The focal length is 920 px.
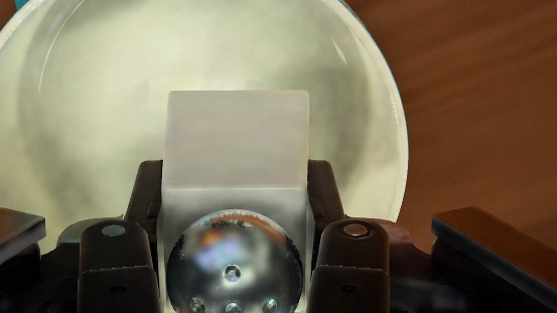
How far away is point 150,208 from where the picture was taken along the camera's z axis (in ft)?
0.584

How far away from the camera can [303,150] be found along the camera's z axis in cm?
19.6

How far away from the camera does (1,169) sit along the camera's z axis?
0.280 meters

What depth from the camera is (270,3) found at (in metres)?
0.302

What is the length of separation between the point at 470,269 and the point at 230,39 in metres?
0.170

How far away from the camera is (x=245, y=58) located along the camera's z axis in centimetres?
30.8

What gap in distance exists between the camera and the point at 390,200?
0.267 meters

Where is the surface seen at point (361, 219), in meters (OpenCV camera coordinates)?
(0.015, 0.012, 0.169)

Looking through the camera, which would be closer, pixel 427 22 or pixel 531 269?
pixel 531 269

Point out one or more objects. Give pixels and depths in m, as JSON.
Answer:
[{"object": "salt cellar", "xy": [241, 266], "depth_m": 0.163}]

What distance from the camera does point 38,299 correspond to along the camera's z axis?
0.513ft

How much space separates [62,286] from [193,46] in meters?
0.160

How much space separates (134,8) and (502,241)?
0.594ft

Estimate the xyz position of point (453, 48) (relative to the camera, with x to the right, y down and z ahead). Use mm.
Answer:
(59, -36, 313)

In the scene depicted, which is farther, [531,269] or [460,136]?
[460,136]

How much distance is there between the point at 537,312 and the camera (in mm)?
141

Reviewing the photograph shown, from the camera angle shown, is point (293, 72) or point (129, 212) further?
point (293, 72)
